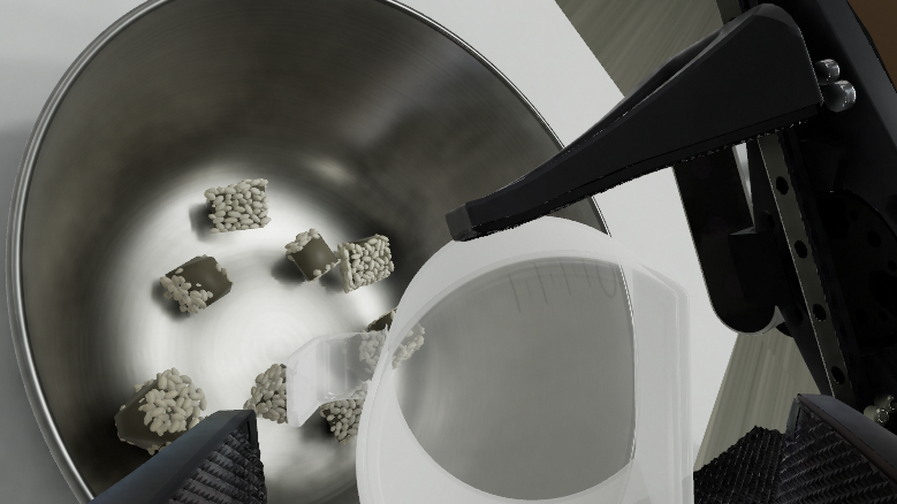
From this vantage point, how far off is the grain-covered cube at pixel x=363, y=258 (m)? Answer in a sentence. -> The grain-covered cube at pixel x=363, y=258 has a depth from the camera of 0.319 meters.
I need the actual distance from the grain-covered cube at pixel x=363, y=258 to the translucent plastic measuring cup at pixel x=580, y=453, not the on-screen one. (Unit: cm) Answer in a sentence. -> Taking depth into account, the grain-covered cube at pixel x=363, y=258 and the translucent plastic measuring cup at pixel x=580, y=453 are 22.2 centimeters apart.
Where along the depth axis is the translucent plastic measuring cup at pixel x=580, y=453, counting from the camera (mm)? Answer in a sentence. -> The range from the camera to the translucent plastic measuring cup at pixel x=580, y=453 is 110 millimeters.
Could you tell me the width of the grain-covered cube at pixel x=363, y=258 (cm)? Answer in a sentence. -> The true width of the grain-covered cube at pixel x=363, y=258 is 2.2 centimeters.
